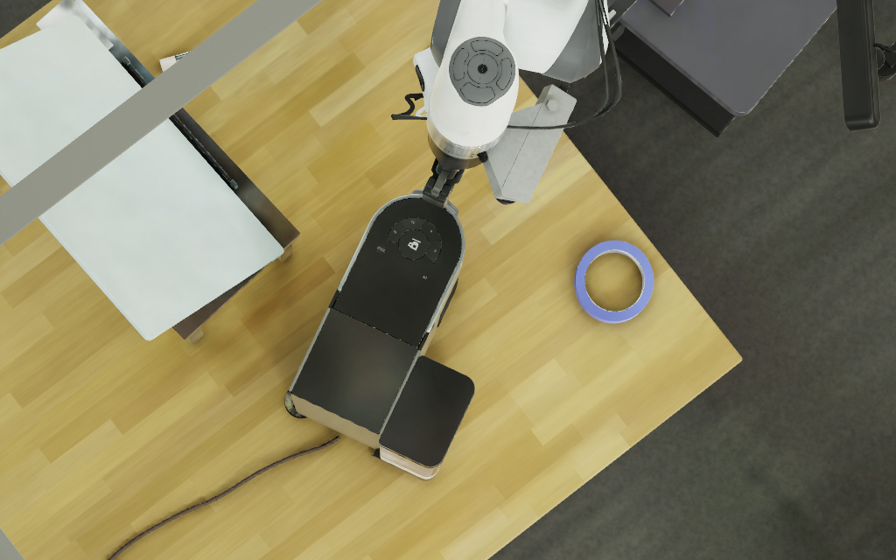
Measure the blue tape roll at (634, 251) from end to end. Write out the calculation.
Actual size ≈ 10.4 cm
Edges: (613, 240), (613, 322)
Size in pixels = 322 − 240 = 82 px
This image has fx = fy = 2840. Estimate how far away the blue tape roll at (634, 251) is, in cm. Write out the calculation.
Distance = focal length × actual size ÷ size in pixels = 2840 × 10.4 ÷ 82 = 360.2 cm
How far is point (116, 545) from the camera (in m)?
3.541
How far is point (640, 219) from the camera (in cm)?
432.7
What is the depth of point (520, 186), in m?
3.099
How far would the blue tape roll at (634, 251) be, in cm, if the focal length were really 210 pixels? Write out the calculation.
Distance = focal length × actual size ÷ size in pixels = 210 × 10.4 ÷ 82 = 26.6 cm
